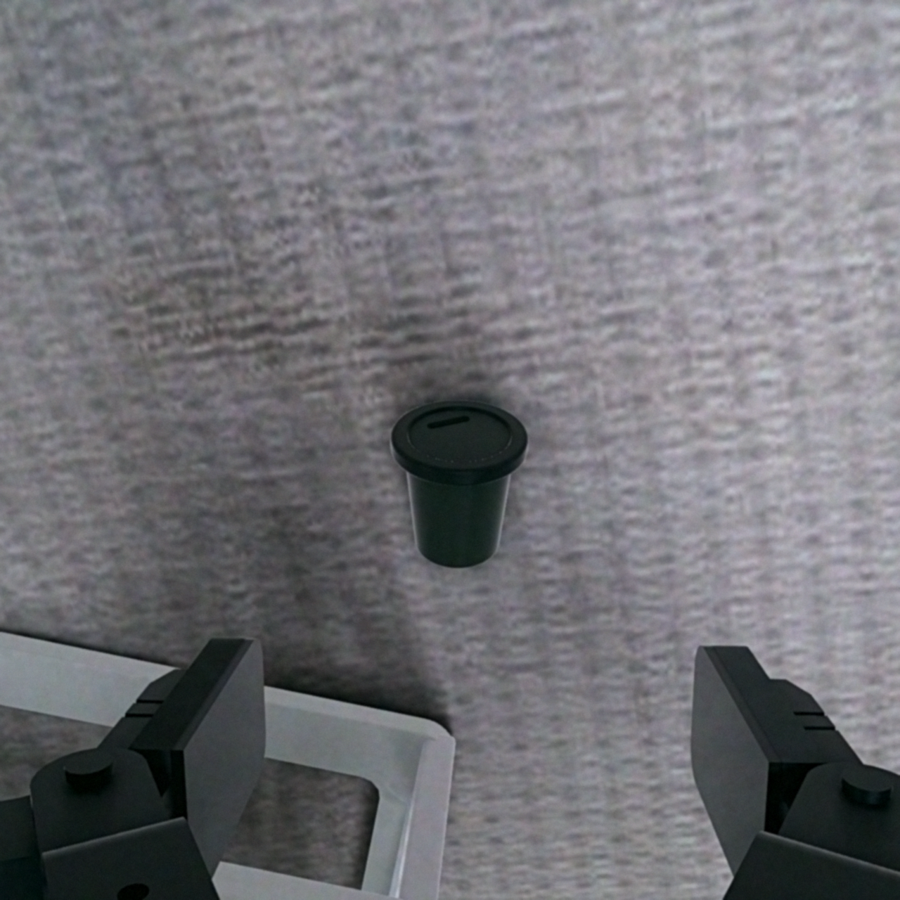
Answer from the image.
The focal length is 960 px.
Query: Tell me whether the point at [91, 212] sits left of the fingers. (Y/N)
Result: Y
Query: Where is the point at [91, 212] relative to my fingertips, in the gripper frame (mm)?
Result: left by 88 mm, then up by 77 mm, then forward by 81 mm
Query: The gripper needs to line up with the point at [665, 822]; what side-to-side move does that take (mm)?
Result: right by 51 mm
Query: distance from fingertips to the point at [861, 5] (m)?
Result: 0.152 m
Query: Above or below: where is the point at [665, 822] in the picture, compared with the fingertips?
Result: below
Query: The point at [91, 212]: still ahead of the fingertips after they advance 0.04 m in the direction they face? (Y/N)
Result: Y
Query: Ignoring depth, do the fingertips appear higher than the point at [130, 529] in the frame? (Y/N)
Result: N
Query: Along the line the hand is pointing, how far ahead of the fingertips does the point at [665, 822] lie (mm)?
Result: 103 mm
